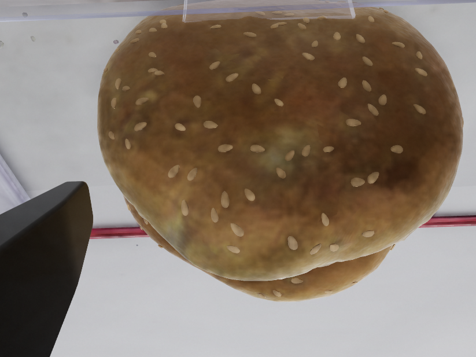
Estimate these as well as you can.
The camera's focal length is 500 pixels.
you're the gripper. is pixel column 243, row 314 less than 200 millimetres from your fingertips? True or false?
False.
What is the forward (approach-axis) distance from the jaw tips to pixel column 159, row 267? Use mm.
169 millimetres.
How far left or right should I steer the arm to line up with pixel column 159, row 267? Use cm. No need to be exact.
Left 6 centimetres.
